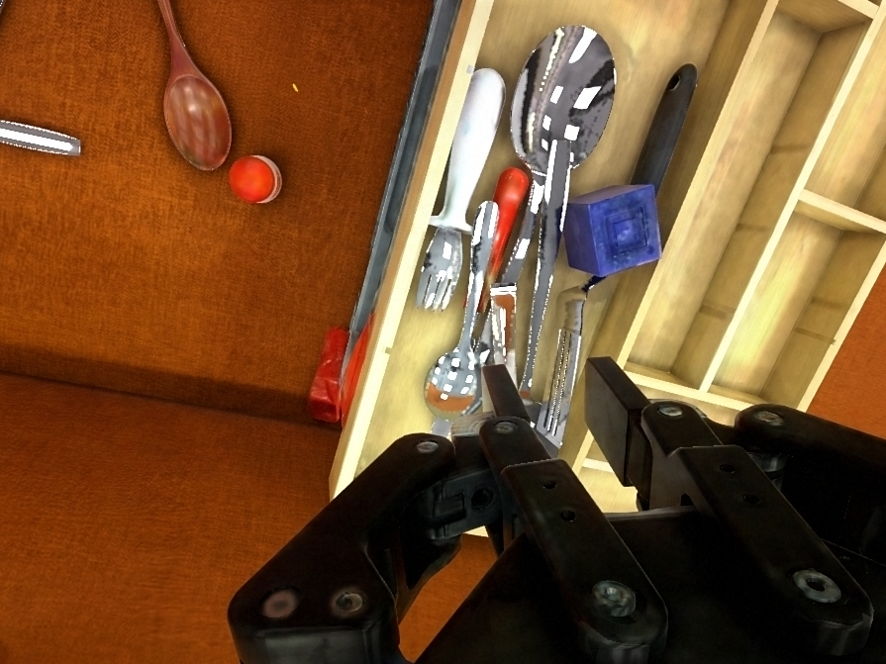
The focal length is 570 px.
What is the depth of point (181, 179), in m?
0.41
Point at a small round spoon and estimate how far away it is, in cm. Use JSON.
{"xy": [446, 384], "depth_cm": 35.7}
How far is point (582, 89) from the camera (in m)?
0.32
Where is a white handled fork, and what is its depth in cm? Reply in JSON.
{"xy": [483, 125], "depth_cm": 30.9}
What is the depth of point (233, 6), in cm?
37.9
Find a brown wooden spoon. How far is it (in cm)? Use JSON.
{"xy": [192, 90], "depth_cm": 38.4}
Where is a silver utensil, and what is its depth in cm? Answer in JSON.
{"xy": [552, 186], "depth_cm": 32.6}
